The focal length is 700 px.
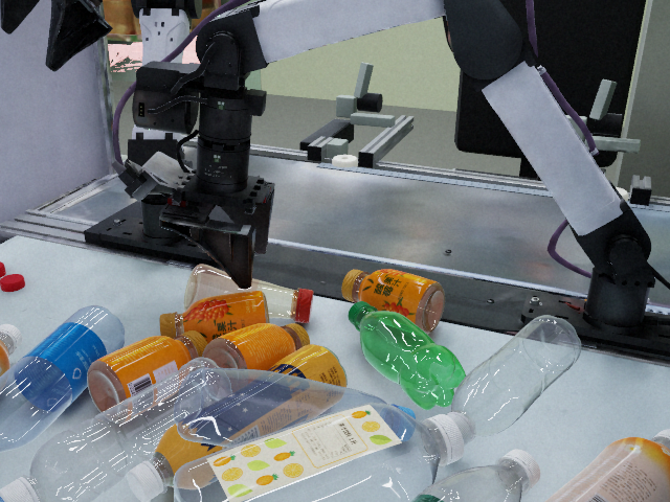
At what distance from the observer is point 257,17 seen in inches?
26.49

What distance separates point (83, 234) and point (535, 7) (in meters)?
1.417

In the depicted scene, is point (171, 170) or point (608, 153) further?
point (608, 153)

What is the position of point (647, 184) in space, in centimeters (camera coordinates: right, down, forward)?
(53.7, -11.4, 121.8)

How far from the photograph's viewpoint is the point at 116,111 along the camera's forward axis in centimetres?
77.7

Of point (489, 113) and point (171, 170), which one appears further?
point (489, 113)

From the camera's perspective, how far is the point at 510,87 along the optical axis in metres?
0.684

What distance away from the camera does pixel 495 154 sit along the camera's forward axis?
7.008 feet

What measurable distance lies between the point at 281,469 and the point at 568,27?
68.53 inches

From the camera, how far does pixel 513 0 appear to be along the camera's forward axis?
6.358 feet

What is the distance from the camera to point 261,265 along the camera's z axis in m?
0.981

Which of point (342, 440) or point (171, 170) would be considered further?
point (171, 170)

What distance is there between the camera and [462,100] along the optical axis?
2099 mm

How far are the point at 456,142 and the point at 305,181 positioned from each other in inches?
38.23

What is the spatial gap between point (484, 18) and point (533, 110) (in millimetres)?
110

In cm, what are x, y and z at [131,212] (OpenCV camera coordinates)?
(-32.4, -6.1, 110.6)

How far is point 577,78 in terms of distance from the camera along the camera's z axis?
1.961 m
